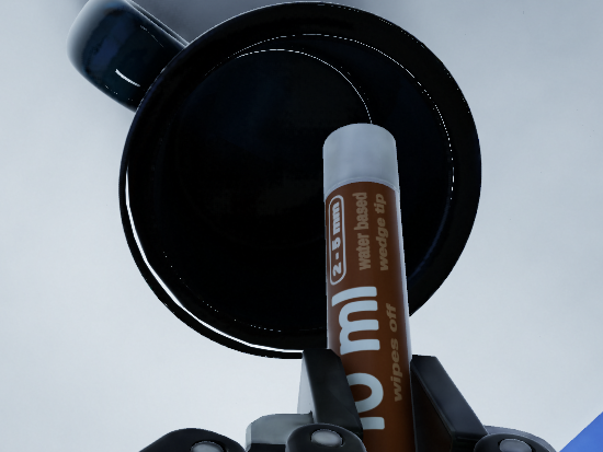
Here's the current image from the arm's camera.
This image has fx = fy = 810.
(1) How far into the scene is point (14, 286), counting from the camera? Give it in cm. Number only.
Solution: 32.0
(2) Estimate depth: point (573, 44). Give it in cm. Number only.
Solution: 32.6
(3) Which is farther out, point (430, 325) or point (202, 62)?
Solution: point (430, 325)
